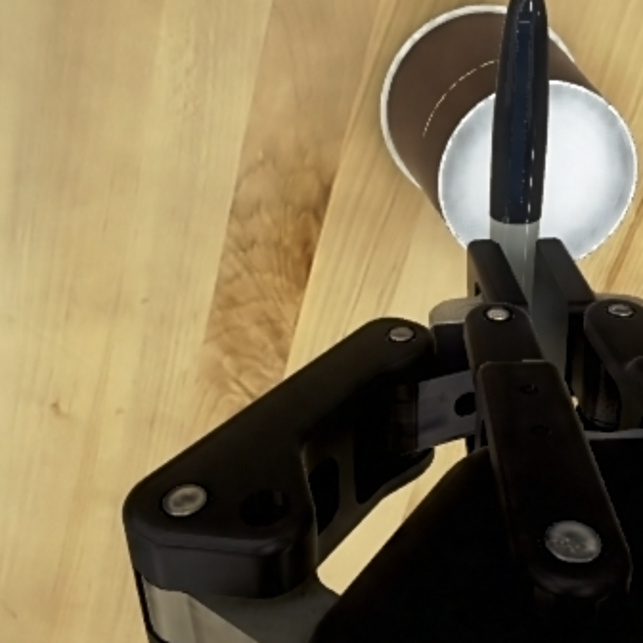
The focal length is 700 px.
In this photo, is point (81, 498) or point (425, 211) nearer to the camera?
point (425, 211)

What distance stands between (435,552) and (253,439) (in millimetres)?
30

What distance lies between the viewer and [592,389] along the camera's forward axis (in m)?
0.128

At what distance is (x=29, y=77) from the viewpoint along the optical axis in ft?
0.986

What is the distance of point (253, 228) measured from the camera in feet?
1.078

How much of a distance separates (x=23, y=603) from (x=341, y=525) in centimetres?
39.6

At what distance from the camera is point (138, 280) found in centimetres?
34.4

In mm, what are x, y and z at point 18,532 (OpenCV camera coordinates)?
(-163, 113, 422)

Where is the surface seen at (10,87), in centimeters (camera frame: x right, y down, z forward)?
(-13.0, -10.0, 30.3)

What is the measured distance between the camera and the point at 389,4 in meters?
0.277

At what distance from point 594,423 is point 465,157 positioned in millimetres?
103

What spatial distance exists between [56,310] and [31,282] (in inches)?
0.70

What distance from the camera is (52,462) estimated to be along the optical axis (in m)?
0.398

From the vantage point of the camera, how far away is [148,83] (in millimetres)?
299

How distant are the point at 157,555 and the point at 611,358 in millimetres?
74

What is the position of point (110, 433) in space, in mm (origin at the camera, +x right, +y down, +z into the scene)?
(-108, 56, 388)

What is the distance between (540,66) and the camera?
13.9 cm

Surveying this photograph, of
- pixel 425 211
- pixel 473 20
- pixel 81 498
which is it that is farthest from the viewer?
pixel 81 498

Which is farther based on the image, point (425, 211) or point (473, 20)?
point (425, 211)

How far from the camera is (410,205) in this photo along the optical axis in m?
0.319

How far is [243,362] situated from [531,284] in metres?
0.220

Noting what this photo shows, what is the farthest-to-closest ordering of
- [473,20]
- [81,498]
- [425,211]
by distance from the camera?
[81,498] → [425,211] → [473,20]
